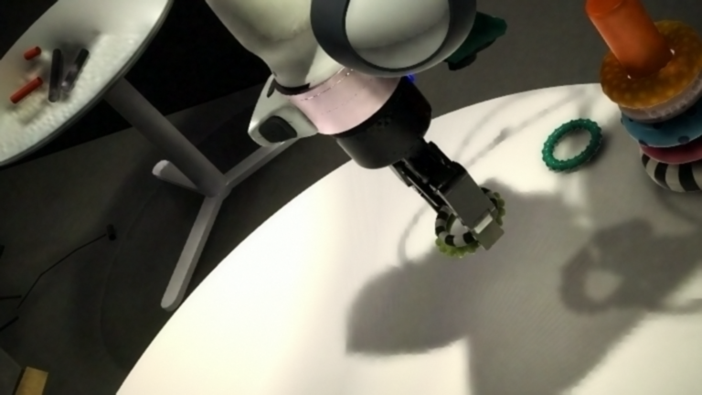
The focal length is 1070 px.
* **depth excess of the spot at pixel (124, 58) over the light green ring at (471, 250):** 1836 mm
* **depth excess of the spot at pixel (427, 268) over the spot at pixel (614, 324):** 182 mm
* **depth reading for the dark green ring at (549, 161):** 1038 mm
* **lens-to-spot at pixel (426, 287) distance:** 1046 mm
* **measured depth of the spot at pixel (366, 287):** 1100 mm
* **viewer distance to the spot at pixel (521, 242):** 1007 mm
